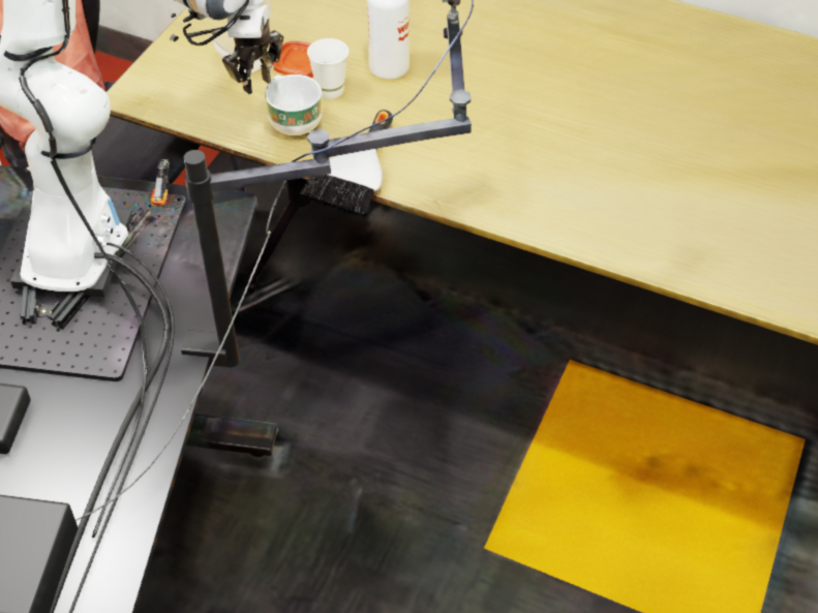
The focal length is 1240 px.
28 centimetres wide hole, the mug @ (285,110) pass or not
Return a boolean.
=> True
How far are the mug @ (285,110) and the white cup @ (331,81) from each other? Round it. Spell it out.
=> Seventeen centimetres
